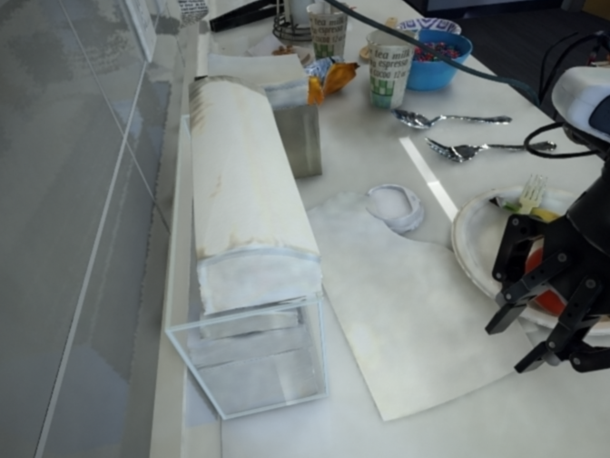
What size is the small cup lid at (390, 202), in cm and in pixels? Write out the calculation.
True size ≈ 8.3 cm
Edge pixels: (372, 188), (419, 224)
Size in pixels = √((419 - 372)² + (224 - 188)²) = 59 px
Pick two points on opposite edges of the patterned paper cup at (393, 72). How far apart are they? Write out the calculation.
True size ≈ 7.2 cm
Edge pixels: (369, 66), (408, 76)
Size in pixels = √((408 - 369)² + (76 - 66)²) = 40 px
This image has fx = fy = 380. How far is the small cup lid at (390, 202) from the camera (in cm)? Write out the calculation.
Depth = focal length · true size / size in pixels = 380 · 8.3 / 59 = 53.5 cm
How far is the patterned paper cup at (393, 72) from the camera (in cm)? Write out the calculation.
Depth = focal length · true size / size in pixels = 380 · 7.2 / 40 = 68.4 cm
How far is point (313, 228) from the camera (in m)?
0.50
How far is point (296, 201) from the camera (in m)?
0.25
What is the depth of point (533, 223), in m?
0.30
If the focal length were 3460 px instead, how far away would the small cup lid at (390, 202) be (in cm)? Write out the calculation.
Depth = focal length · true size / size in pixels = 3460 · 8.3 / 59 = 486.7 cm
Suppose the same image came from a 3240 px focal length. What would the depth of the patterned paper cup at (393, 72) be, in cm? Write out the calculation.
Depth = focal length · true size / size in pixels = 3240 · 7.2 / 40 = 583.2 cm
